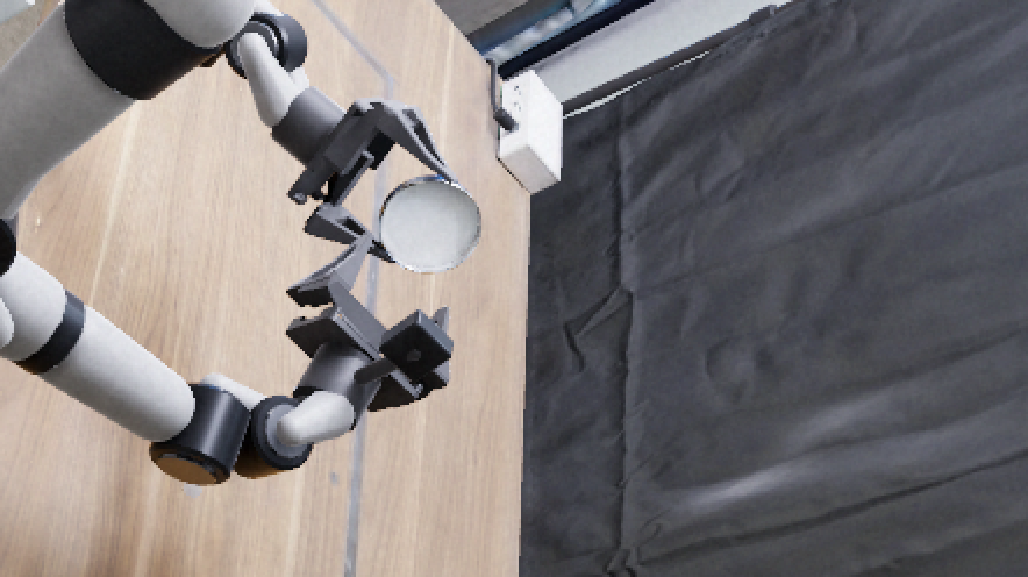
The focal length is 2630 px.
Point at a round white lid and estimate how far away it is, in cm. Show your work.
Location: (417, 222)
Edge pixels: (379, 224), (480, 224)
Span in pixels = 480 - 379 = 101 px
Real span: about 8.5 cm
Distance from the camera = focal length * real span / span in pixels = 2630 * 8.5 / 101 = 221.3 cm
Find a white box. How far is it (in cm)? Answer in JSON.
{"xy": [538, 126], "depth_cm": 310.0}
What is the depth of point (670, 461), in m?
2.83
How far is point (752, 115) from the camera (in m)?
3.12
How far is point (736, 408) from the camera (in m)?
2.86
